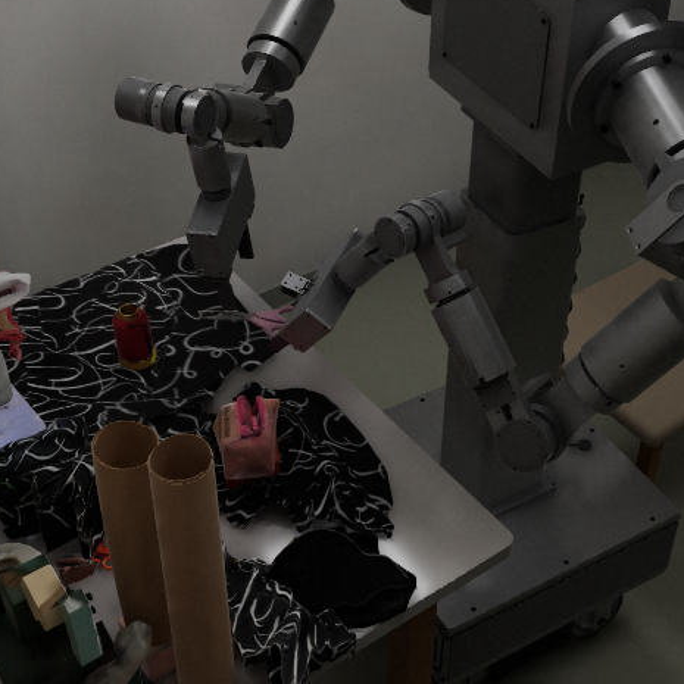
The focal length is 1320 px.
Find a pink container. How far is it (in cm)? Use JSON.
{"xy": [234, 428], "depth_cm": 183.4}
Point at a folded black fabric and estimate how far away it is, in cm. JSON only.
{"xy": [362, 599], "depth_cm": 174.5}
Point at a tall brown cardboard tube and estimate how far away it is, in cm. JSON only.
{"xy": [174, 494], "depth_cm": 140.1}
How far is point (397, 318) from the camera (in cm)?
347.8
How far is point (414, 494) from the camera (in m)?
1.941
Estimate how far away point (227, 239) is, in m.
1.783
